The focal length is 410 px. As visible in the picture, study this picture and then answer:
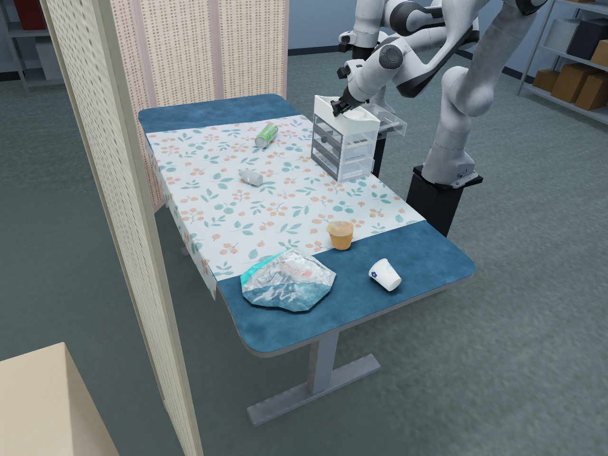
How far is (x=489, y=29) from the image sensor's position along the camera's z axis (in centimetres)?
127.2

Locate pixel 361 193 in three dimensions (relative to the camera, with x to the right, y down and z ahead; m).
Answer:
(0.207, -0.124, 1.489)

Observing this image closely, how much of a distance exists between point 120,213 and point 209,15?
1.854 meters

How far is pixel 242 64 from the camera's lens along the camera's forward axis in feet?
8.329

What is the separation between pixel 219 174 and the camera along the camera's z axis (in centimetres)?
153.6

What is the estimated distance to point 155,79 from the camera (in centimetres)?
215.7

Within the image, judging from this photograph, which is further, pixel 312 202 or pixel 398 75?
pixel 312 202

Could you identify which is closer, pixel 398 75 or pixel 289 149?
pixel 398 75

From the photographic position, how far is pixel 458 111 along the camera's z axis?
1440mm

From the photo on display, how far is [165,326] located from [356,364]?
1.170m

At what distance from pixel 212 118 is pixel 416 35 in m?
0.948

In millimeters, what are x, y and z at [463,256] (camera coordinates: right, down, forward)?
(481, 87, 1250)

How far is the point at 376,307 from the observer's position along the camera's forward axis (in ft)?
3.519

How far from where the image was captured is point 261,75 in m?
2.652

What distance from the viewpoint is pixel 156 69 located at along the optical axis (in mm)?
2141

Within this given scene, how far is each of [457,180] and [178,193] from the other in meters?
1.016

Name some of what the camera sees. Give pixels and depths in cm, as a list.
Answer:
- green drink can (264,135): 169.2 cm
- snack bag (293,284): 107.4 cm
- white paper cup (382,274): 110.2 cm
- orange jelly cup (343,229): 123.2 cm
- white organizer (343,142): 143.4 cm

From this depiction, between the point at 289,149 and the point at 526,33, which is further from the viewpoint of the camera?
the point at 289,149
